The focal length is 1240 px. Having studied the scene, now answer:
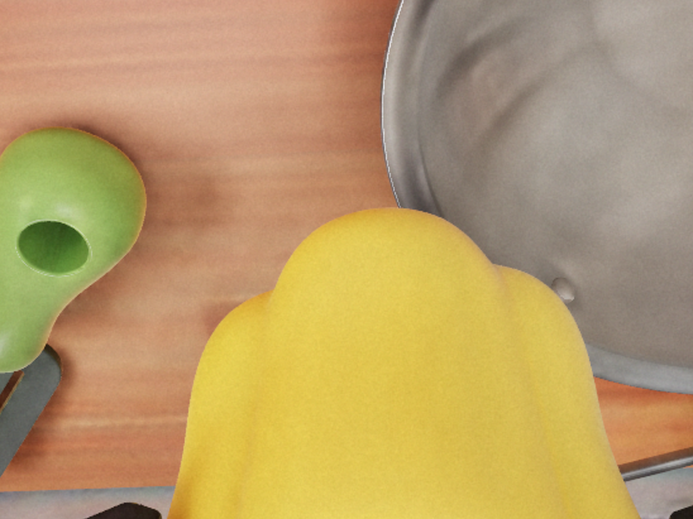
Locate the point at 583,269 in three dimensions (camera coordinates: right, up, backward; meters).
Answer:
(0.035, -0.001, -0.179)

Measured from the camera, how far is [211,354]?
126 millimetres

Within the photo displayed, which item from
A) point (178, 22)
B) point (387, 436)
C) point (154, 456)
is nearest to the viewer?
point (387, 436)

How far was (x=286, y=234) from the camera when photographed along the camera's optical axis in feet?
0.66

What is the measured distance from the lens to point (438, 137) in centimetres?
15.9

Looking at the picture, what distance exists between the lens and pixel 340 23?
174 mm

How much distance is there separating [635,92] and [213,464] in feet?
0.31

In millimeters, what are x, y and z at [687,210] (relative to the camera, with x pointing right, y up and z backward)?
(51, 7, -184)

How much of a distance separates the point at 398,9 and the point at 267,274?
0.259 feet

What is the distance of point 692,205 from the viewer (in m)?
0.18

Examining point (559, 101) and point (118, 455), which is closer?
point (559, 101)

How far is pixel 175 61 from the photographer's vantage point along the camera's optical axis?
7.05 inches

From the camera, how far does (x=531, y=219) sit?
176 mm

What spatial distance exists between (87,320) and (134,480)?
0.150 feet

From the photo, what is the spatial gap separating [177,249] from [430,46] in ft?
0.23

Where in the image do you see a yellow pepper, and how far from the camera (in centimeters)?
(378, 445), 9.8 centimeters

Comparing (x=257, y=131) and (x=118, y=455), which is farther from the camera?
(x=118, y=455)

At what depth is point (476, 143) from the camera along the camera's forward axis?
16.9 cm
